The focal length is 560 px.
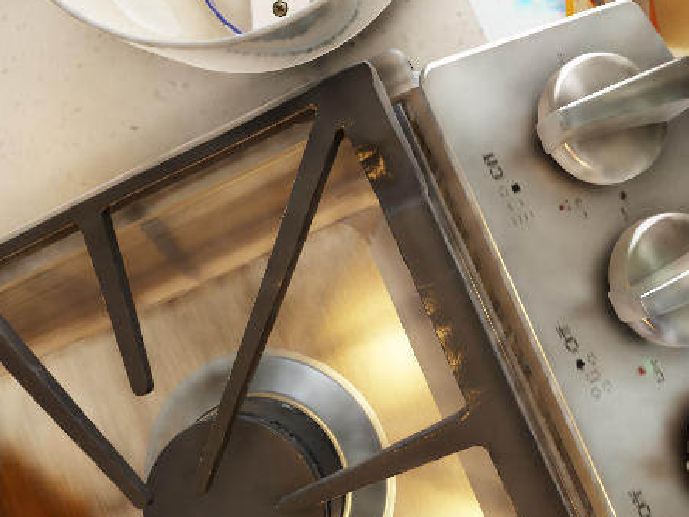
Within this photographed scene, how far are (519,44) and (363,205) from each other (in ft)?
0.342

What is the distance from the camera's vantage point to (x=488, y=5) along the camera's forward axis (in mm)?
828

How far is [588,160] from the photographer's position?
0.653ft

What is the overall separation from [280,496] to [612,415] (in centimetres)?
14.7

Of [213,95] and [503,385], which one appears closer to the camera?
[503,385]

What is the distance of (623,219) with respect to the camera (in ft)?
0.699

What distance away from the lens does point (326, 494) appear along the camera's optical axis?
21.4cm

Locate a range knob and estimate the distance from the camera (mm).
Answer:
(685, 289), 176 mm

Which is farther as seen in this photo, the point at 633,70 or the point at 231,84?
the point at 231,84

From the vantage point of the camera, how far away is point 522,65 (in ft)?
0.717

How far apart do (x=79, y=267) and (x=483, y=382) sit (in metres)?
0.203

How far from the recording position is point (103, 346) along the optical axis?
12.73 inches

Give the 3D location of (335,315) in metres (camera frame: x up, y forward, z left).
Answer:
(-0.029, 0.291, 0.003)

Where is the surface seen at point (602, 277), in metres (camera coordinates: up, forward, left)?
(-0.007, 0.209, -0.101)

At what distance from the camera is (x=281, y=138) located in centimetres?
25.1

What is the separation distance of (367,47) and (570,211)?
119 mm

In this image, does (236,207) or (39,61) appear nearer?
(236,207)

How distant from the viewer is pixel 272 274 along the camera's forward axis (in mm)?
219
